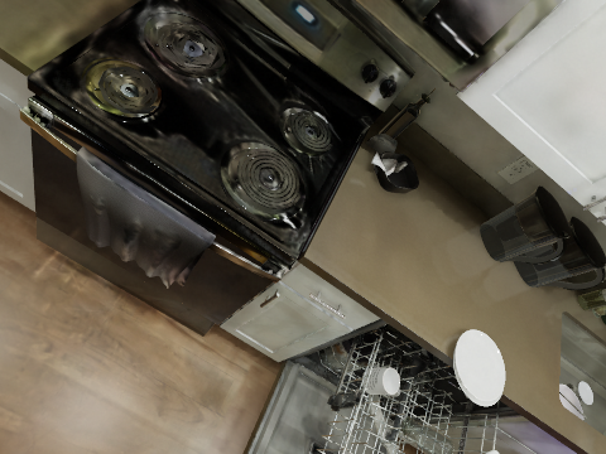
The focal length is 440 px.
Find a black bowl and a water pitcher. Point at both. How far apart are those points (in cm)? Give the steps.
Black bowl: at (400, 179), depth ≈ 148.4 cm
Water pitcher: at (547, 225), depth ≈ 137.2 cm
Gap across the image ≈ 46.6 cm
Depth gap = 148.4 - 137.2 = 11.2 cm
Total distance = sqrt(gap across the image^2 + depth gap^2) = sqrt(46.6^2 + 11.2^2) = 47.9 cm
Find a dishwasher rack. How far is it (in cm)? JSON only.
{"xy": [422, 360], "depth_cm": 154.8}
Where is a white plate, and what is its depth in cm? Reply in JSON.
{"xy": [475, 357], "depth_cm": 129.7}
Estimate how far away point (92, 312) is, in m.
1.683
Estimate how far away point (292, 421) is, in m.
1.717
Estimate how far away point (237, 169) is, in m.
1.163
